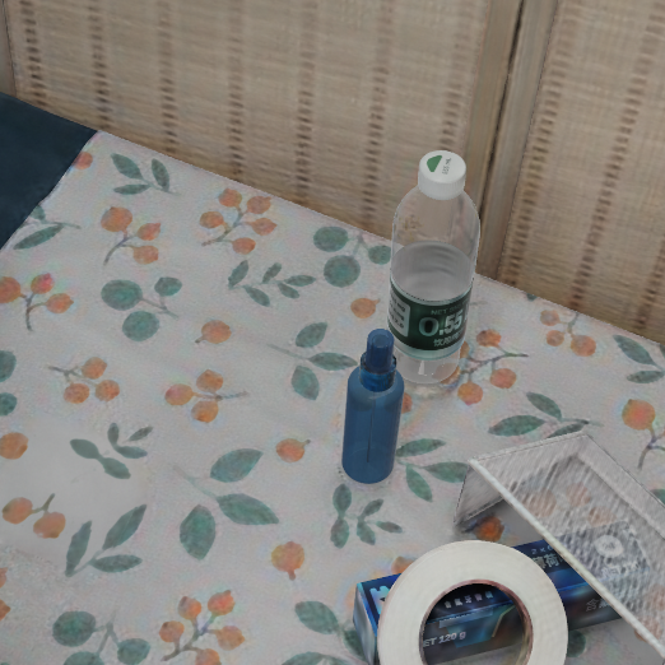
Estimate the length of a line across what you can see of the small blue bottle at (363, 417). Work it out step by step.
Physical span ≈ 4.1 cm
Edges: (345, 416), (399, 421)
Apparent span = √((399 − 345)² + (421 − 416)²) = 54 px
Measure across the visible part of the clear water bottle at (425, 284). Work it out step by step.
Physical span ≈ 6.2 cm
Edges: (390, 281), (471, 290)
Apparent span = √((471 − 390)² + (290 − 281)²) = 81 px
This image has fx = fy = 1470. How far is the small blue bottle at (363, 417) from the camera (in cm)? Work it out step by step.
Distance = focal length × physical span ÷ apparent span = 1470 × 4.1 ÷ 54 = 111.6 cm
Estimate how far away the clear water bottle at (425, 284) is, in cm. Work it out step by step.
Distance = focal length × physical span ÷ apparent span = 1470 × 6.2 ÷ 81 = 112.5 cm
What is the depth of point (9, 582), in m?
1.08
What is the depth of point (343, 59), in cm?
130.2
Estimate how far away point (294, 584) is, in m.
1.09
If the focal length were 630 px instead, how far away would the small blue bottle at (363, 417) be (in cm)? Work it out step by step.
Distance = focal length × physical span ÷ apparent span = 630 × 4.1 ÷ 54 = 47.8 cm
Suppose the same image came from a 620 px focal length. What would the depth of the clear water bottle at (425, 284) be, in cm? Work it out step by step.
Distance = focal length × physical span ÷ apparent span = 620 × 6.2 ÷ 81 = 47.5 cm
